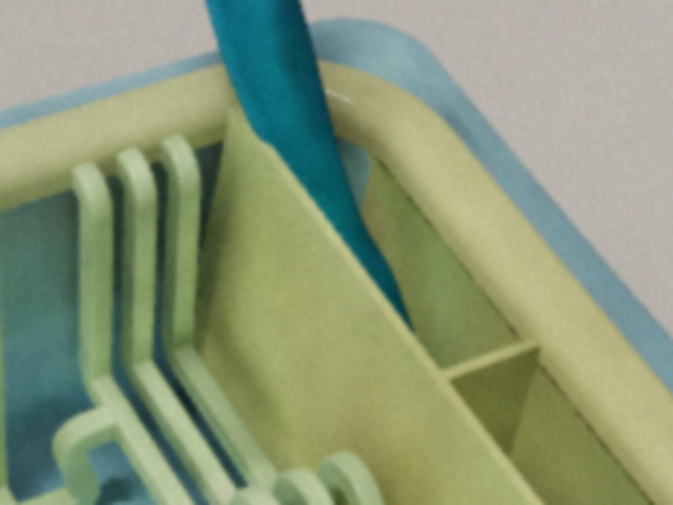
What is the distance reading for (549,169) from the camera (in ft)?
1.821

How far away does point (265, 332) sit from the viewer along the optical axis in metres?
0.408

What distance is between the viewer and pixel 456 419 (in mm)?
364

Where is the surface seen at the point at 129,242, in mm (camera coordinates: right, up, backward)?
(-32, 2, -403)

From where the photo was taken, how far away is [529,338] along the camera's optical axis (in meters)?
0.380

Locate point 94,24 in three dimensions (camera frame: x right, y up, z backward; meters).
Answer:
(-0.053, 0.050, -0.577)

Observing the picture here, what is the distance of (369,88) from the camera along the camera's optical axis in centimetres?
40.7

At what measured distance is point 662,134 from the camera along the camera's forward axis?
1.857ft

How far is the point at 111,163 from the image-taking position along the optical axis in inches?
15.63

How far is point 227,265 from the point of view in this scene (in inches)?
16.31

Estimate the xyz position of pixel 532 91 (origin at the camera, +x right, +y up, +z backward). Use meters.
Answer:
(0.043, 0.035, -0.573)

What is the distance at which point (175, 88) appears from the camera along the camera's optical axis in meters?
0.403
